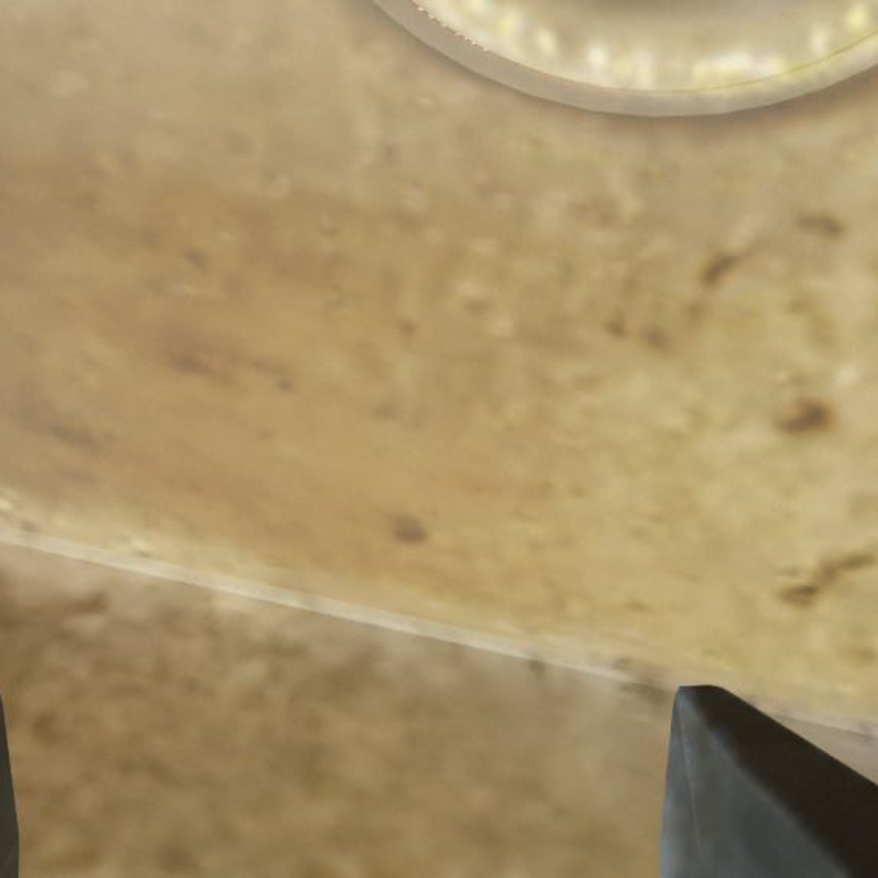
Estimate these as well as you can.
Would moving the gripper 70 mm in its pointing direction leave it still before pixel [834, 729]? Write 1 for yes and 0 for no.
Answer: 1
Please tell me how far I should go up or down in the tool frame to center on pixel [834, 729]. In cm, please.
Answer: 9.8 cm down
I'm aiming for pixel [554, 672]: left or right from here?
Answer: right
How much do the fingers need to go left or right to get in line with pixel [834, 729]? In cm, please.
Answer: 7.9 cm right
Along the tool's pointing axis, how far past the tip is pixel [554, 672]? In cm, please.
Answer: about 14.9 cm
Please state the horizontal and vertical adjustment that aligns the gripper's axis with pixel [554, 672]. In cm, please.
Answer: 3.3 cm right / 9.5 cm down
